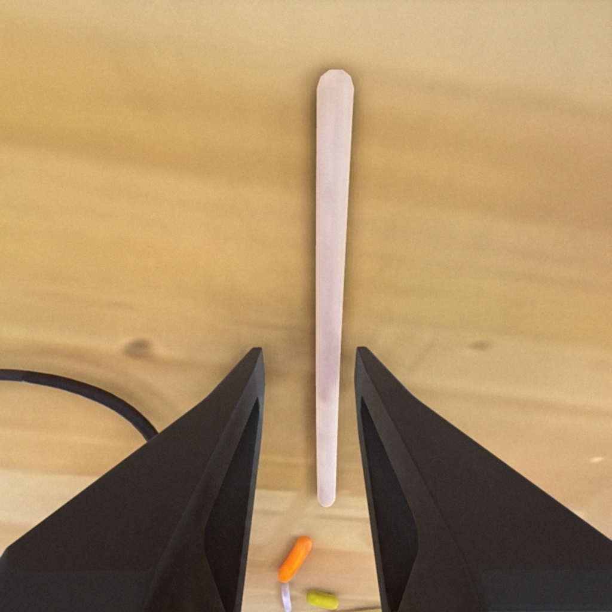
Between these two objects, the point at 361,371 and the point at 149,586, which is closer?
the point at 149,586

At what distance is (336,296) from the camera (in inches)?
4.11

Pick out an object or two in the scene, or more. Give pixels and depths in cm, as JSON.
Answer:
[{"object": "black power cord", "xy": [30, 375], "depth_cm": 11.4}, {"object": "pale pink stick", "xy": [328, 311], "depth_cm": 10.7}]

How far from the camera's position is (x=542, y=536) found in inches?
1.78

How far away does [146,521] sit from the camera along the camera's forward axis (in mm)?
48

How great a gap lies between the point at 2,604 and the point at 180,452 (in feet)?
0.086

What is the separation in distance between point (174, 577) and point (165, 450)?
0.019 meters

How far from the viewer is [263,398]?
0.115 meters

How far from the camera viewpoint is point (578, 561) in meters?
0.042

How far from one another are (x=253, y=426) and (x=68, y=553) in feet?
0.201

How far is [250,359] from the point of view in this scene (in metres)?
0.103

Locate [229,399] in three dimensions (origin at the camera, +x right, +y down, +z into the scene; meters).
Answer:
(-0.016, 0.020, 0.080)

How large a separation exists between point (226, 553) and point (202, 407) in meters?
0.038

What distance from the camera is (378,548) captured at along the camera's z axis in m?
0.090

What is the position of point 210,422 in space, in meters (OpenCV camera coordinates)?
(-0.018, 0.022, 0.071)

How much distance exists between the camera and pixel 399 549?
87mm

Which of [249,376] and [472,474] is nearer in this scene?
[472,474]

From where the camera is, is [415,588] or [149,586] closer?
[149,586]
